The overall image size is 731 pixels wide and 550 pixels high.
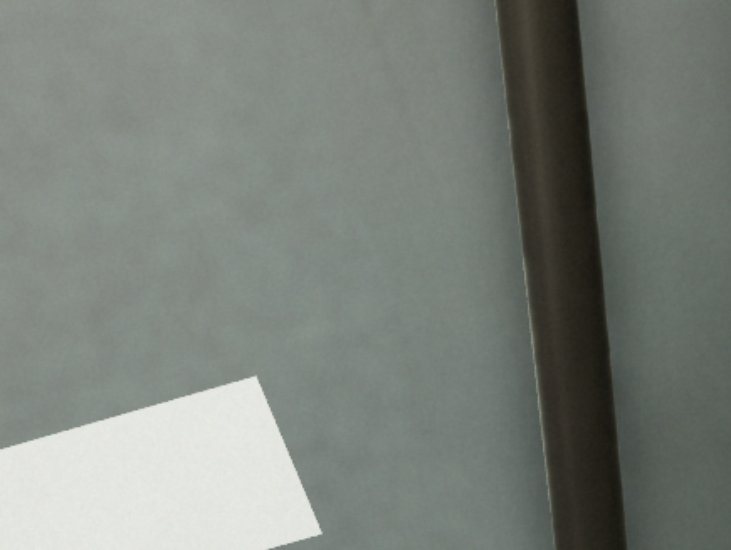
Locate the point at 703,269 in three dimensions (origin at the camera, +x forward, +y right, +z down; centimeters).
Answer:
(9.8, 1.6, 0.0)

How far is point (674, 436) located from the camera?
102 millimetres

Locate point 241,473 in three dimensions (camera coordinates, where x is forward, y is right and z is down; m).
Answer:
(0.104, -0.006, 0.010)

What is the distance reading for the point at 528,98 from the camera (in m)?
0.07

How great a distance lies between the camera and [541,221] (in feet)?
0.24

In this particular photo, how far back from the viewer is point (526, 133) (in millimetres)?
73

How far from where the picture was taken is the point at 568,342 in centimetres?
7.7

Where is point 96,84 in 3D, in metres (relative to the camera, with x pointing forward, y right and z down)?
(0.096, -0.012, -0.009)

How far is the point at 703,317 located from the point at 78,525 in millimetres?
34

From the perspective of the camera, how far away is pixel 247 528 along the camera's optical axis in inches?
4.16

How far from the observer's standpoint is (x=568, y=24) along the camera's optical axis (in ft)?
0.23

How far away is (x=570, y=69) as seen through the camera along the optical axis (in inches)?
2.85

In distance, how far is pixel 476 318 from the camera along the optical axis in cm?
10.0
